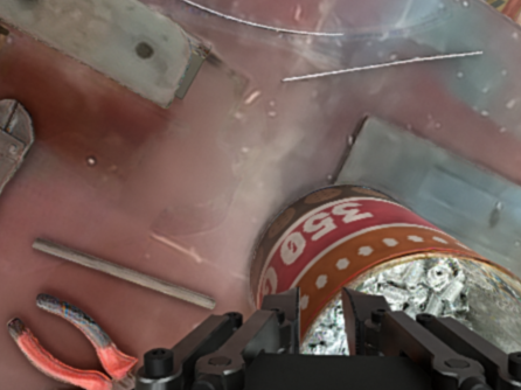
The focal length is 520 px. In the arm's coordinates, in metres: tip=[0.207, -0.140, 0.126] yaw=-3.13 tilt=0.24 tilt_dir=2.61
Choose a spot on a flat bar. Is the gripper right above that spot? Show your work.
Flat bar: at (168, 286)
Going straight down, the gripper lands at: (263, 196)
Gap right in the image ~ -0.074 m
Gap up in the image ~ -0.065 m
Image right, in the arm's axes = (cos(yaw), sin(yaw)) = (cos(-3.13), sin(-3.13)) = (-1.000, -0.012)
Image up, in the arm's axes = (-sin(yaw), cos(yaw)) = (0.012, -1.000)
Move = gap right * image right + gap up * image up = -0.074 * (-1.000, -0.012) + (-0.065) * (0.012, -1.000) = (0.073, 0.066) m
New position = tip + move = (0.207, -0.140) + (0.073, 0.066) = (0.280, -0.074) m
Length of the move = sqrt(0.073**2 + 0.066**2) = 0.098 m
Lined up (within 0.02 m)? 0.098 >= 0.02, so no
